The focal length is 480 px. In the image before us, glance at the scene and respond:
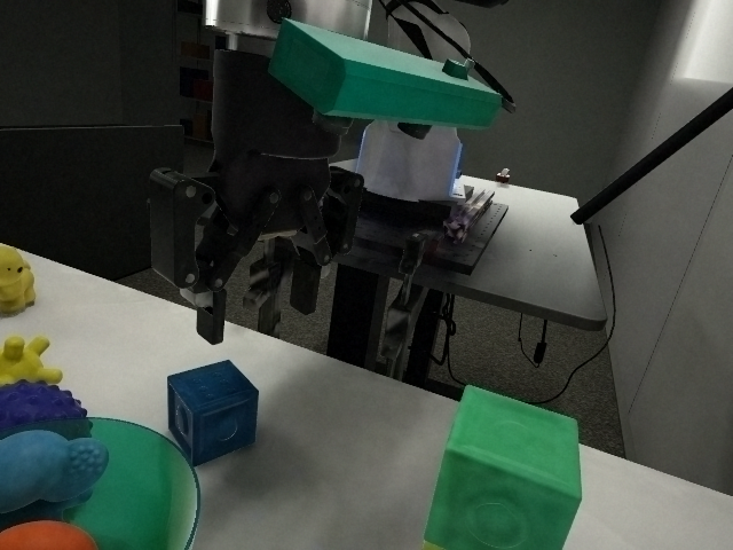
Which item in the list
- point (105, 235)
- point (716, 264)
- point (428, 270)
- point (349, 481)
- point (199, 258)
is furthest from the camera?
point (105, 235)

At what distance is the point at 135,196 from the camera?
6.739 feet

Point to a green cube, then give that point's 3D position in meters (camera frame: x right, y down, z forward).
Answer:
(499, 450), at (0.057, 0.075, 0.205)

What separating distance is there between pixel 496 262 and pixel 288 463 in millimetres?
375

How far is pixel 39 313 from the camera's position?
0.554m

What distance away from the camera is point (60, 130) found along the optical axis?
166.8cm

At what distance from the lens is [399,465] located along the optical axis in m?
0.410

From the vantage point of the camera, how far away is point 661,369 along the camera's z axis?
4.656ft

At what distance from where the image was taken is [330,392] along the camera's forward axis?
1.617 ft

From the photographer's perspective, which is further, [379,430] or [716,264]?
[716,264]

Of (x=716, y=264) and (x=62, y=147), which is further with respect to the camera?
(x=62, y=147)

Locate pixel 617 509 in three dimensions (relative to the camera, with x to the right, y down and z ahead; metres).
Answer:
(0.209, 0.195, 0.400)

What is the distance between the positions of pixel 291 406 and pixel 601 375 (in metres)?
1.789

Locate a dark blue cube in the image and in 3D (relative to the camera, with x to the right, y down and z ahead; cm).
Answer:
(215, 414), at (-11.7, 10.8, 37.3)

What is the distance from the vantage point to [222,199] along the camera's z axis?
26.5 cm

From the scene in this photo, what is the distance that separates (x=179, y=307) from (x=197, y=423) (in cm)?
28.5

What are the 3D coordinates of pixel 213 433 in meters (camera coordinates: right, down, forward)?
(-0.120, 0.125, 0.379)

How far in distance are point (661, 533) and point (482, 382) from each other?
1.384 metres

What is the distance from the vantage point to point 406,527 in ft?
1.159
